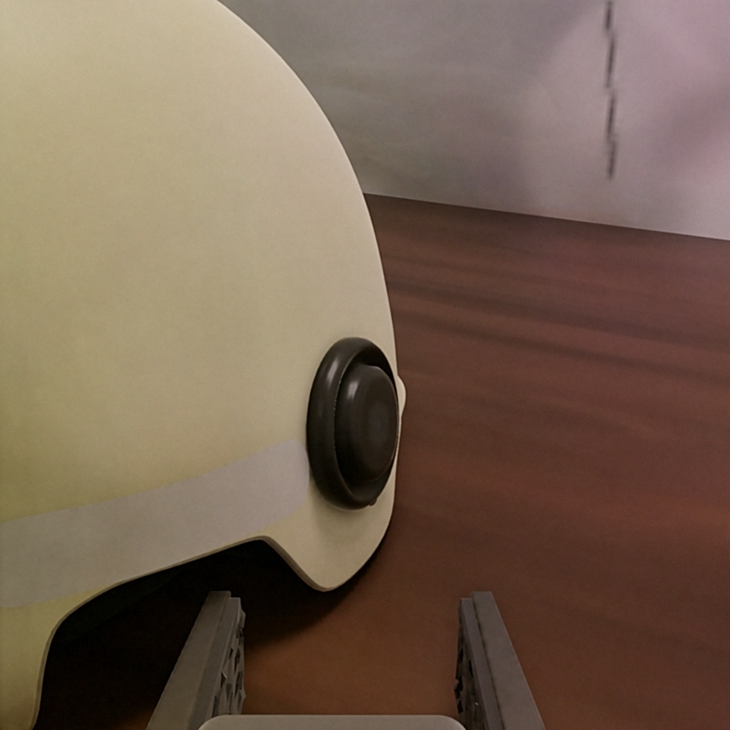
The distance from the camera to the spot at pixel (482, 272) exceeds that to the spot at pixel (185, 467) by 0.264 m.
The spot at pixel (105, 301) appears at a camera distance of 0.148 m.
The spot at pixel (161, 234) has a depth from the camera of 0.155 m.
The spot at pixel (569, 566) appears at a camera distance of 0.221 m.
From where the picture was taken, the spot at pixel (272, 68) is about 0.201 m away.
